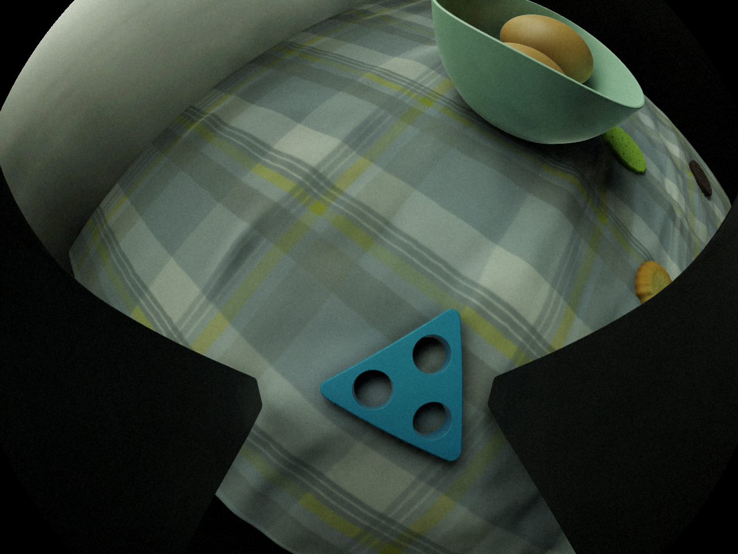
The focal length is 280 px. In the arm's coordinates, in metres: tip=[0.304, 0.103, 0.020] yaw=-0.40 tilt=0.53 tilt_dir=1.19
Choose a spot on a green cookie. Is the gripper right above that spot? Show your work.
Green cookie: at (624, 155)
Where the gripper would land: (375, 393)
Gap right in the image ≈ 0.170 m
Gap up in the image ≈ 0.125 m
Image right, in the arm's axes = (cos(yaw), sin(yaw)) = (cos(-0.40), sin(-0.40)) = (0.921, -0.389)
Image up, in the arm's axes = (-sin(yaw), cos(yaw)) = (0.389, 0.921)
Move = gap right * image right + gap up * image up = 0.170 * (0.921, -0.389) + 0.125 * (0.389, 0.921) = (0.205, 0.049) m
Target = tip + move = (0.304, 0.103) + (0.205, 0.049) = (0.509, 0.152) m
Distance to move = sqrt(0.205^2 + 0.049^2) = 0.211 m
Lined up (within 0.02 m)? 0.211 >= 0.02, so no
